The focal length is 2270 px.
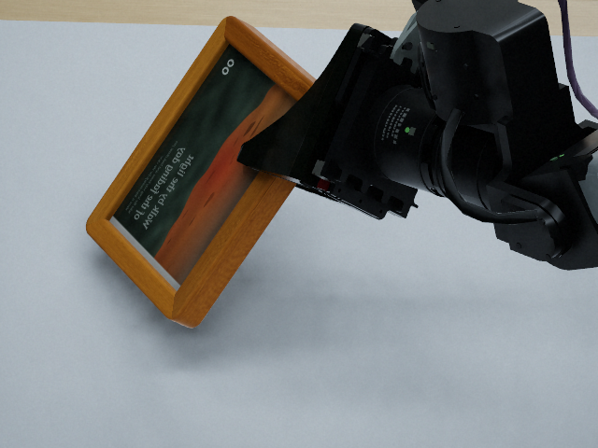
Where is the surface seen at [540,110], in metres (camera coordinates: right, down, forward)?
(0.131, -0.062, 1.233)

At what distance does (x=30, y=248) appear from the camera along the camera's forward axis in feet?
4.90

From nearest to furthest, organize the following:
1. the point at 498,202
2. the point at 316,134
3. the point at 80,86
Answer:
the point at 498,202 → the point at 316,134 → the point at 80,86

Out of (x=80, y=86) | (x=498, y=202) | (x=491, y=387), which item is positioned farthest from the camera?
(x=80, y=86)

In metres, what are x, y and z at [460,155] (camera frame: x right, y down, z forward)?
(0.090, -0.038, 1.268)

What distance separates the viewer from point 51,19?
66.23 inches

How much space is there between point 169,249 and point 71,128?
0.609 feet

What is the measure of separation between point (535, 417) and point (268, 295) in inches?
7.61

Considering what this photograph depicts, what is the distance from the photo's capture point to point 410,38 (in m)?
1.33

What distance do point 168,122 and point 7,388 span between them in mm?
200

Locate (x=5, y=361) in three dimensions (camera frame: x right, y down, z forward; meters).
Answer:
(-0.185, 0.087, 1.425)

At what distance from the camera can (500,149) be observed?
4.088 feet

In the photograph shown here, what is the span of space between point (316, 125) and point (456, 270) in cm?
20.3

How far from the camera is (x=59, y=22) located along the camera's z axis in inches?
65.03

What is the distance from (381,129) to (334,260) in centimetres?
20.0

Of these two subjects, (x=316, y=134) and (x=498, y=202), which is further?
(x=316, y=134)

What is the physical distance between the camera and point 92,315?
1.45 metres

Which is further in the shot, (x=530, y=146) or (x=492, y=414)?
(x=492, y=414)

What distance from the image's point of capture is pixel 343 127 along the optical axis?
1.32m

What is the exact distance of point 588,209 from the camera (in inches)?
46.70

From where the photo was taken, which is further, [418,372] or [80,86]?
[80,86]

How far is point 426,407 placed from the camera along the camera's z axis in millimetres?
1409

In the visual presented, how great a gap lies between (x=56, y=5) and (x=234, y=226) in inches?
14.77
